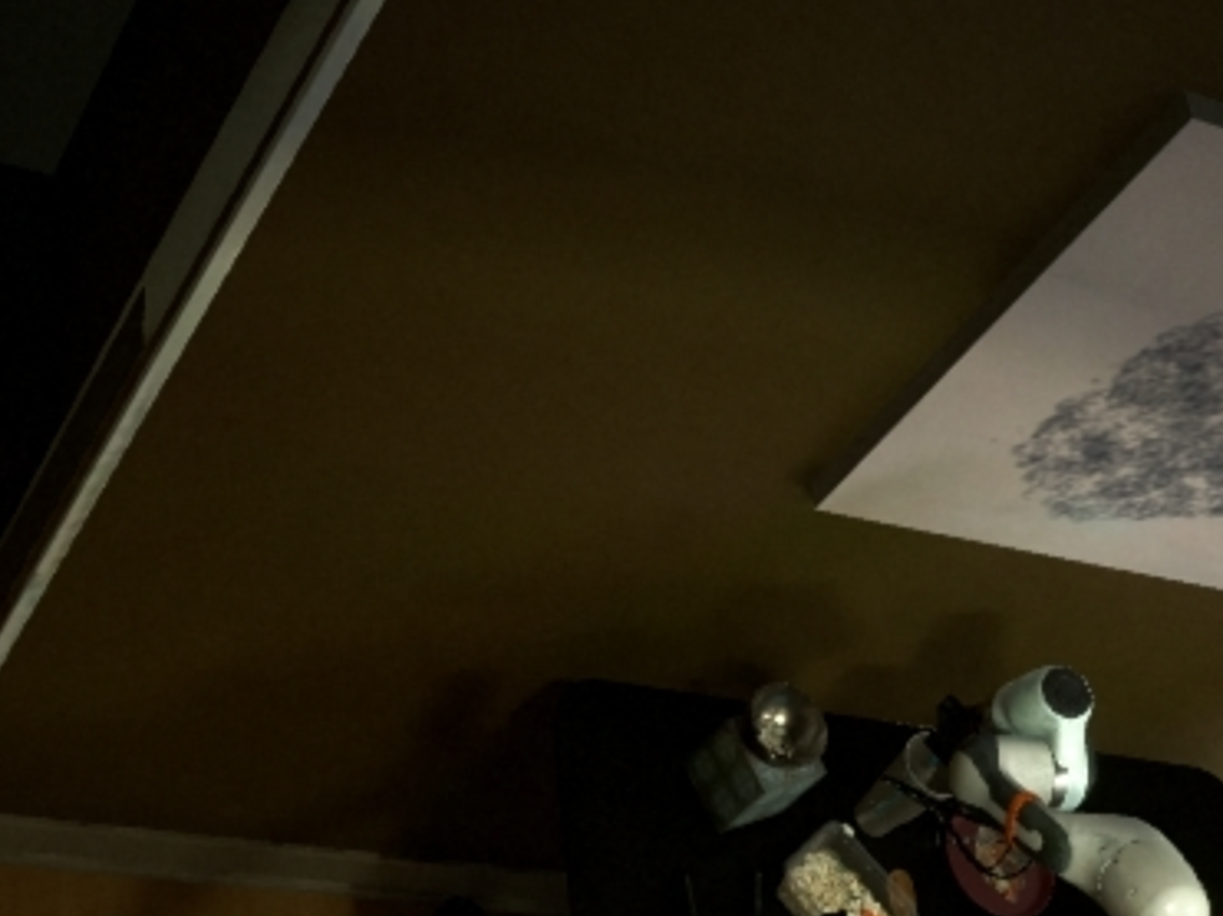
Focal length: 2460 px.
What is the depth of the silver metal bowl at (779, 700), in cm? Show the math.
Real size ≈ 12.4 cm
Edge pixels: (752, 695), (817, 760)
Size in the image = sqrt((817 - 752)^2 + (760 - 695)^2) = 92 px
Distance from the camera = focal length * real size / size in the image = 2460 * 12.4 / 92 = 331.6 cm
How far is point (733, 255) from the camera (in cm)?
263.5
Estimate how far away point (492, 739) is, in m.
3.490
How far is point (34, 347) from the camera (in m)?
4.011
